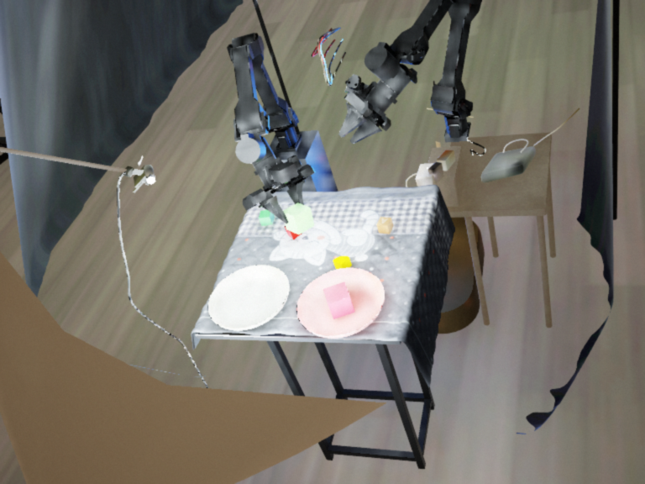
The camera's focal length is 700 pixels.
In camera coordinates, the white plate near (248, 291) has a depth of 1.7 m.
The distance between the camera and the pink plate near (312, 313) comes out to 1.5 m.
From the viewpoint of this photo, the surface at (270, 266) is 1.7 m away.
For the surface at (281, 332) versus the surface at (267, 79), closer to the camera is the surface at (281, 332).
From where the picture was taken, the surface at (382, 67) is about 1.5 m away.
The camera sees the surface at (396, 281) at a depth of 1.5 m.
